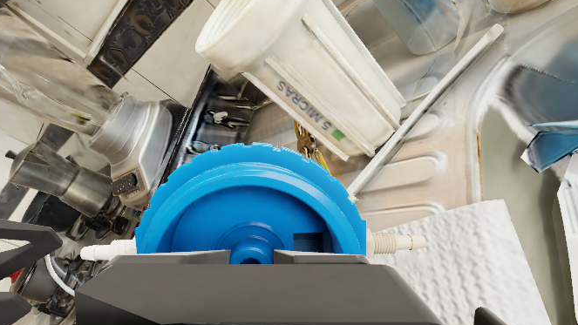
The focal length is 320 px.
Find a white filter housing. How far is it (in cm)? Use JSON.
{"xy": [335, 66], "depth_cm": 26.0}
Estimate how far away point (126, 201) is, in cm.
61.9
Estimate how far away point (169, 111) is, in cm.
60.0
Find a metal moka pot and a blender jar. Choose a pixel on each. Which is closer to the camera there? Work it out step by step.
Metal moka pot: at (61, 183), depth ≈ 79.9 cm
Blender jar: at (3, 71), depth ≈ 42.4 cm
Comparison: 42.4 < 79.9
Closer to the camera: blender jar
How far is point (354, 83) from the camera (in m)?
0.271
